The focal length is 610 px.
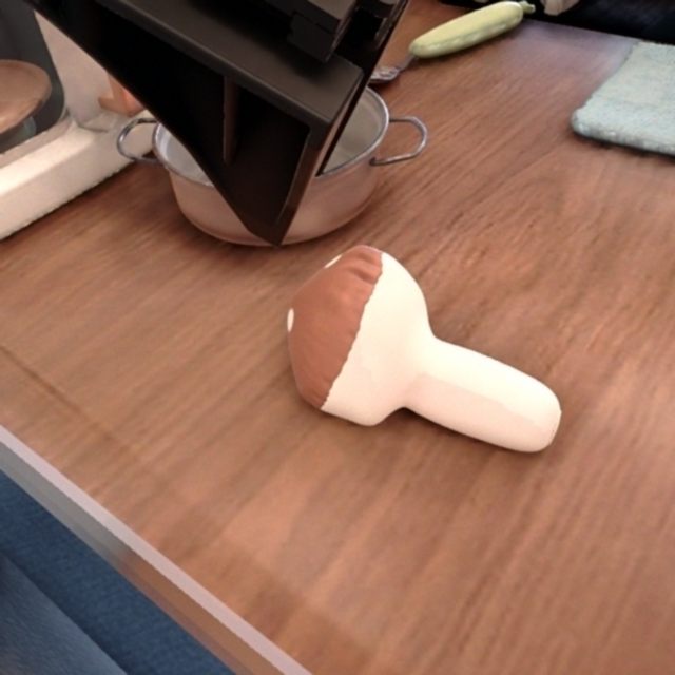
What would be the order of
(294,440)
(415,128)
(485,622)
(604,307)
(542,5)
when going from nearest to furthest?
(485,622), (294,440), (604,307), (415,128), (542,5)

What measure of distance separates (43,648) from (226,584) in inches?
7.08

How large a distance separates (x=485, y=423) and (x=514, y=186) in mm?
144

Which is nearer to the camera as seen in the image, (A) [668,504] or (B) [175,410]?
(A) [668,504]

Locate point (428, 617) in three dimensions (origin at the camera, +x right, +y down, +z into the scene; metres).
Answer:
(0.022, 0.067, 0.148)

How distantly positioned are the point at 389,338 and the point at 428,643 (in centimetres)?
7.4

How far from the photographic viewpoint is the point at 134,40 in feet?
0.499

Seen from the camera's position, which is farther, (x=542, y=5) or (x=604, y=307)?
(x=542, y=5)

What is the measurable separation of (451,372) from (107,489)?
0.104 meters

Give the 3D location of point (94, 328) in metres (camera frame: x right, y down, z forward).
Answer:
(-0.089, -0.003, 0.224)

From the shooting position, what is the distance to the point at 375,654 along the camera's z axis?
14.3 cm

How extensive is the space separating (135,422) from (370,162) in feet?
0.439

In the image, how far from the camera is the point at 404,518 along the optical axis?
0.166 m

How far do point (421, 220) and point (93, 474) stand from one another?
0.159m

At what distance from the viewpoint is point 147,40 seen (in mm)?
150

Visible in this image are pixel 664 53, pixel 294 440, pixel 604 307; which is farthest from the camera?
pixel 664 53

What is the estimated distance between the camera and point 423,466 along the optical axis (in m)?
0.177

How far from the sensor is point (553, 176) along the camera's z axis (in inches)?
10.81

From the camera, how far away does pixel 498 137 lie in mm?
301

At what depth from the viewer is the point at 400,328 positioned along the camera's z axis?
6.49 inches

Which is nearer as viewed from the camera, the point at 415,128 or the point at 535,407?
the point at 535,407

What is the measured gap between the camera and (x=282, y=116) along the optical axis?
154mm

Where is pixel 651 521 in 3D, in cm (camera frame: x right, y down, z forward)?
(8.2, 4.8, 16.1)
